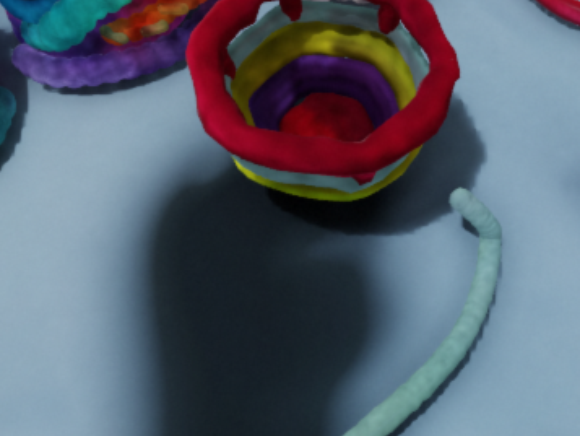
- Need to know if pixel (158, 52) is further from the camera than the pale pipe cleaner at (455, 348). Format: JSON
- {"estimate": true}
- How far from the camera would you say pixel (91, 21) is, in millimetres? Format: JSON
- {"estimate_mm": 213}
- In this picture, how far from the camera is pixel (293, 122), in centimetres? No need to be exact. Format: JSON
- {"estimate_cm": 19}
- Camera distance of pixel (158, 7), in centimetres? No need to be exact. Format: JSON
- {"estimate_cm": 22}
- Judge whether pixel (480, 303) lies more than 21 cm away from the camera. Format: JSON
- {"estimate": false}
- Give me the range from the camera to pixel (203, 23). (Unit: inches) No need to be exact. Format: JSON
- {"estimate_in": 6}
